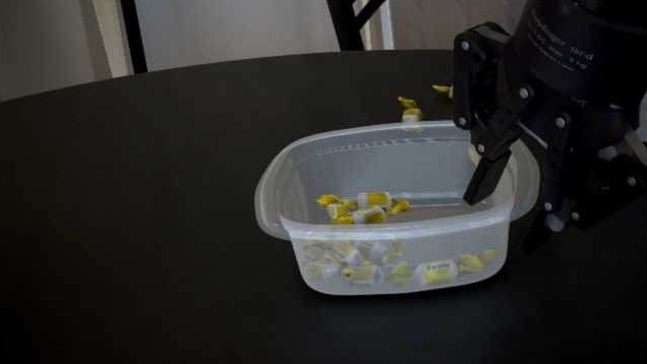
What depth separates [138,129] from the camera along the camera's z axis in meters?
1.06

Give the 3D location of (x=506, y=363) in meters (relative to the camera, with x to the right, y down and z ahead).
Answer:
(0.098, 0.097, 0.646)

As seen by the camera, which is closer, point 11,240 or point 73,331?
point 73,331

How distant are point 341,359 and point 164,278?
6.59 inches

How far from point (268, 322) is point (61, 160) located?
0.36 metres

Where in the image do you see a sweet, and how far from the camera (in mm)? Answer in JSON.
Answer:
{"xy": [411, 105], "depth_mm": 990}

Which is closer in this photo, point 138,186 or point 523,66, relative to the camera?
point 523,66

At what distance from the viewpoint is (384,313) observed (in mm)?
711

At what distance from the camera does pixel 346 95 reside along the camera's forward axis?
107.5cm

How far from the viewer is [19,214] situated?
915mm

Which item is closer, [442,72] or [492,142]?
[492,142]

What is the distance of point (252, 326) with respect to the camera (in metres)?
0.71

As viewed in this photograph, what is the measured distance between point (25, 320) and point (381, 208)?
246 millimetres

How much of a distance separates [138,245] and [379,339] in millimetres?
226

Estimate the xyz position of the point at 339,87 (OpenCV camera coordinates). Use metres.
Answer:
(0.014, -0.085, 1.095)

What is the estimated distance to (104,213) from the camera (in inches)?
35.32

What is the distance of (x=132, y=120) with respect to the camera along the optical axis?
1.08 metres

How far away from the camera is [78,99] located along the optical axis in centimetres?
115.6
